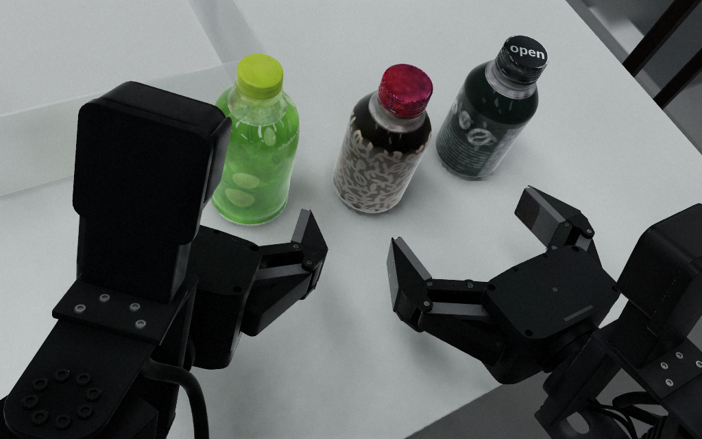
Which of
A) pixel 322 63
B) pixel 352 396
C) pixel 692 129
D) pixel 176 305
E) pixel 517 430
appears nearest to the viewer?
pixel 176 305

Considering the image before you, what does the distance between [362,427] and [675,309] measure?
0.809 feet

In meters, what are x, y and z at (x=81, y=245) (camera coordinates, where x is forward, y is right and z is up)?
(0.308, -0.140, -0.013)

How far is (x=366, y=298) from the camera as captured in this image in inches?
18.95

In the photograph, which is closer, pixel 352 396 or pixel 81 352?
pixel 81 352

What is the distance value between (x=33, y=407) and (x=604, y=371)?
280 mm

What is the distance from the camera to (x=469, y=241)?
0.53 m

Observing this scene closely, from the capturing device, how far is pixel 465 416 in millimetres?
1255

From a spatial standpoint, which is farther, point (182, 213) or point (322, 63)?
point (322, 63)

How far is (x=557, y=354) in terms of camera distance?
1.124 ft

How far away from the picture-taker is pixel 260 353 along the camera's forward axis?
1.450 feet

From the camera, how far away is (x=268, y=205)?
469 millimetres

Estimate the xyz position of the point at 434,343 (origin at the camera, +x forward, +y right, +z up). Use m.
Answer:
(0.474, 0.067, -0.099)

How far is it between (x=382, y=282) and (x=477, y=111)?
0.16 m

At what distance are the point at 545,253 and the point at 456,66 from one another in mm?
324

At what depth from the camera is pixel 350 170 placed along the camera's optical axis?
18.81 inches

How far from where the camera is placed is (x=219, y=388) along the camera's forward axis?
16.70 inches
